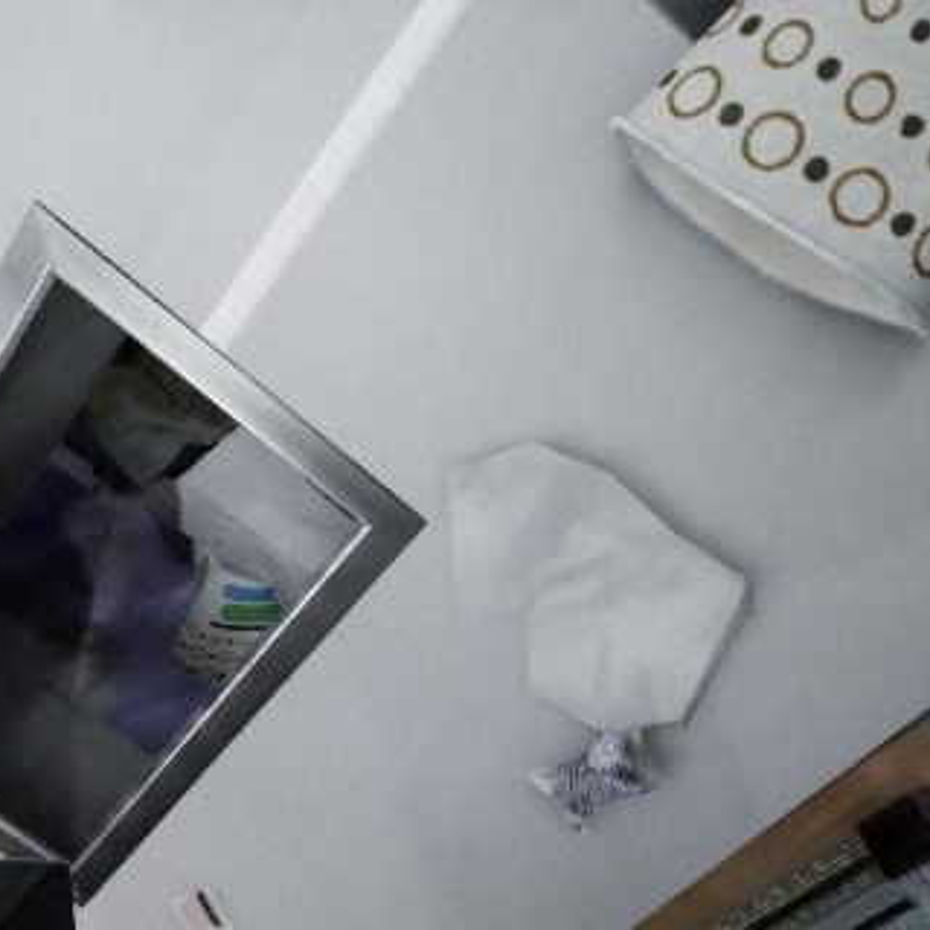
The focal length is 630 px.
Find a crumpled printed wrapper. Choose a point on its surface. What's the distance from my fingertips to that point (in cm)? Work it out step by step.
Where the fingertips would meet: at (517, 866), depth ≈ 6.8 cm
Crumpled printed wrapper: at (608, 777), depth ≈ 26.1 cm
Forward = object depth - fingertip depth = 26.1 - 6.8 = 19.3 cm
Right of the fingertips ≈ 5.4 cm
Down from the fingertips ≈ 8.7 cm
Distance = sqrt(forward^2 + right^2 + down^2) = sqrt(19.3^2 + 5.4^2 + 8.7^2) = 21.8 cm
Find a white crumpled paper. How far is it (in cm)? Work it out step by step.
Pixel: (605, 591)
Edges: (447, 488), (707, 688)
Size in the image = sqrt((707 - 447)^2 + (688 - 488)^2) = 328 px
Actual size ≈ 12.8 cm
Distance = focal length * actual size / size in the image = 630 * 12.8 / 328 = 24.6 cm
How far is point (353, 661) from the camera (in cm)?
27.2
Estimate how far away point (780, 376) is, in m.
0.223
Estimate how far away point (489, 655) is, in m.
0.265
